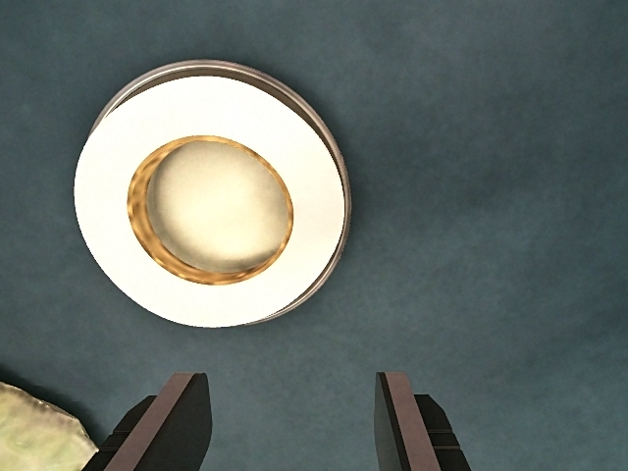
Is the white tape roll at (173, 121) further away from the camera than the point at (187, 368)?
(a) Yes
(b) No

b

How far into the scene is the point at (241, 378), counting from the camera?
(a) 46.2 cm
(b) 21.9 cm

b

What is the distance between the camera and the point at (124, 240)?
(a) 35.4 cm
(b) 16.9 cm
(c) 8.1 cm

b

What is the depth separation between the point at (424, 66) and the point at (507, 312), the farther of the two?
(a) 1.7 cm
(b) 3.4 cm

b

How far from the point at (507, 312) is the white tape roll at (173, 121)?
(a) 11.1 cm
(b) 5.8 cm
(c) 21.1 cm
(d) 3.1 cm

c

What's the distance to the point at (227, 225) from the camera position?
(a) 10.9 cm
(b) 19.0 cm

b

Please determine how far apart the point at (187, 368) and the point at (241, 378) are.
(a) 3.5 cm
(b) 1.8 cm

a

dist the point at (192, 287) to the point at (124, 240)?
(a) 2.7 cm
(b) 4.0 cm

b

